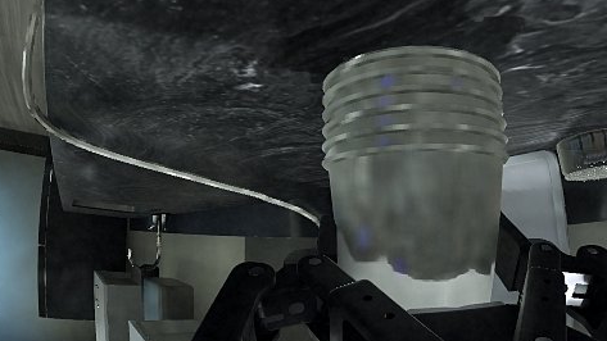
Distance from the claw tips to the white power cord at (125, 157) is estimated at 38 centimeters.
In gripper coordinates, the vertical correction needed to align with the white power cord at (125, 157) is 3 centimeters down.
